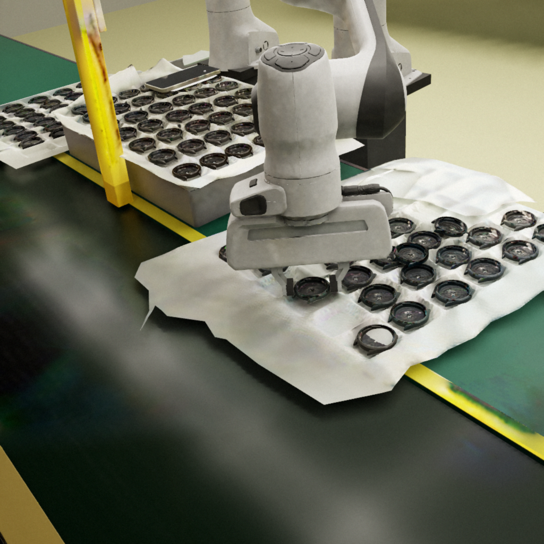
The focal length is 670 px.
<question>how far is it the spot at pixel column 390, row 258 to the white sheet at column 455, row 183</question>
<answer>0.225 m</answer>
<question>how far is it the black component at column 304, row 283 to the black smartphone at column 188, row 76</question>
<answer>0.703 m</answer>
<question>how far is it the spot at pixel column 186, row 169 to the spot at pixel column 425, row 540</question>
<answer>0.690 m</answer>
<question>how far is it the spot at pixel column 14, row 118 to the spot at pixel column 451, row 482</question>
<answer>1.344 m</answer>
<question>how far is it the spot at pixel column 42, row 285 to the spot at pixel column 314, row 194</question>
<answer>0.459 m</answer>
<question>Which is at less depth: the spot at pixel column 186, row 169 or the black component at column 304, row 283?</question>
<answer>the black component at column 304, row 283</answer>
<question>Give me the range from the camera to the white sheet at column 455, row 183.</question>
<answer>1.061 m</answer>
